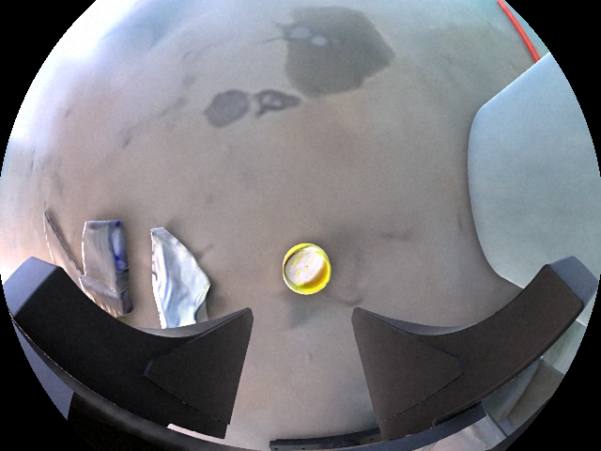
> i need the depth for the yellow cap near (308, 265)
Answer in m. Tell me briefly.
Close to 0.170 m.
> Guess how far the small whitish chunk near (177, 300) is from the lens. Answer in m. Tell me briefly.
It's about 0.167 m away.
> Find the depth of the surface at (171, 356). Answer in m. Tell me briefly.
0.039 m, roughly.
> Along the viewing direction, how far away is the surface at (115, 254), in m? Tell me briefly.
I'd estimate 0.158 m.
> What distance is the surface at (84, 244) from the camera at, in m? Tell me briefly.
It's roughly 0.162 m from the lens.
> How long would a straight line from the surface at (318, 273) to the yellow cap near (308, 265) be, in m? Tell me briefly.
About 0.011 m.
